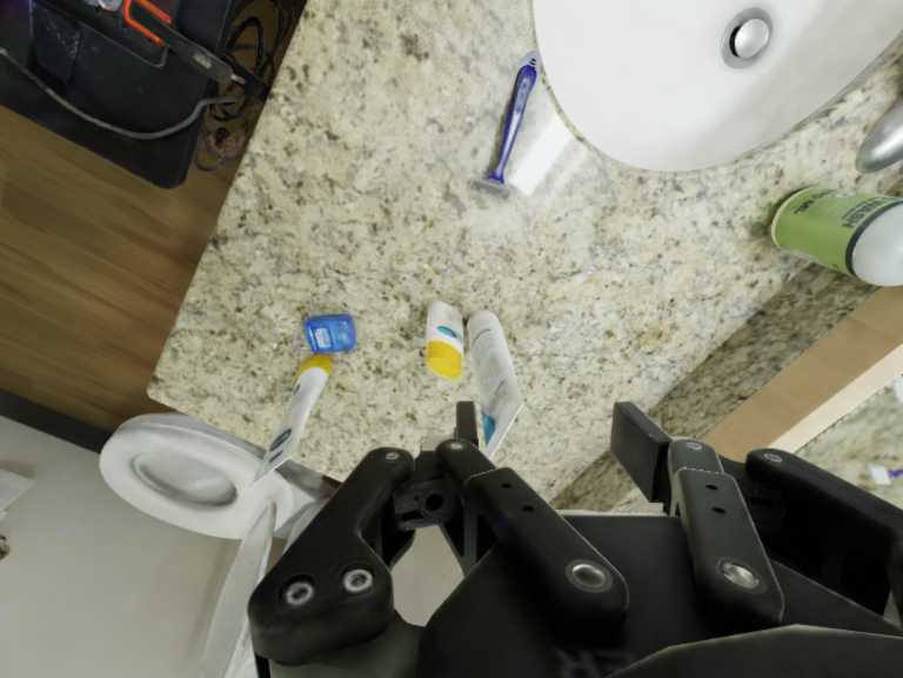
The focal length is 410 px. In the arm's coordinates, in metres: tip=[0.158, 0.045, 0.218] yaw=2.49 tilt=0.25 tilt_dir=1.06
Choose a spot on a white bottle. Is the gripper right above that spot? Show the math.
White bottle: pixel (439, 312)
Where the gripper would land: (480, 242)
Gap right in the picture ≈ -0.044 m
Gap up in the picture ≈ -0.066 m
Picture right, in the arm's axes = (cos(yaw), sin(yaw)) = (cos(2.49), sin(2.49)) = (-0.795, 0.606)
Picture up, in the arm's axes = (-sin(yaw), cos(yaw)) = (-0.606, -0.795)
Move = gap right · picture right + gap up · picture up = -0.044 · (-0.795, 0.606) + (-0.066) · (-0.606, -0.795) = (0.075, 0.026) m
Target = tip + move = (0.158, 0.045) + (0.075, 0.026) = (0.233, 0.071) m
Distance to move = √(0.075² + 0.026²) = 0.079 m
Lined up (within 0.02 m)? 0.079 ≥ 0.02, so no
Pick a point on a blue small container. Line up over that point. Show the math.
Blue small container: pixel (316, 332)
Where the gripper would land: (480, 242)
Gap right in the picture ≈ -0.180 m
Gap up in the picture ≈ -0.096 m
Picture right, in the arm's axes = (cos(yaw), sin(yaw)) = (cos(2.49), sin(2.49)) = (-0.795, 0.606)
Picture up, in the arm's axes = (-sin(yaw), cos(yaw)) = (-0.606, -0.795)
Move = gap right · picture right + gap up · picture up = -0.180 · (-0.795, 0.606) + (-0.096) · (-0.606, -0.795) = (0.201, -0.033) m
Target = tip + move = (0.158, 0.045) + (0.201, -0.033) = (0.359, 0.012) m
Distance to move = √(0.201² + (-0.033)²) = 0.204 m
Lined up to begin with (within 0.02 m)? 0.204 ≥ 0.02, so no
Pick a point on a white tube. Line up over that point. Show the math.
White tube: pixel (275, 450)
Where the gripper would land: (480, 242)
Gap right in the picture ≈ -0.195 m
Gap up in the picture ≈ -0.156 m
Picture right, in the arm's axes = (cos(yaw), sin(yaw)) = (cos(2.49), sin(2.49)) = (-0.795, 0.606)
Picture up, in the arm's axes = (-sin(yaw), cos(yaw)) = (-0.606, -0.795)
Move = gap right · picture right + gap up · picture up = -0.195 · (-0.795, 0.606) + (-0.156) · (-0.606, -0.795) = (0.250, 0.006) m
Target = tip + move = (0.158, 0.045) + (0.250, 0.006) = (0.408, 0.051) m
Distance to move = √(0.250² + 0.006²) = 0.250 m
Lined up to begin with (within 0.02 m)? 0.250 ≥ 0.02, so no
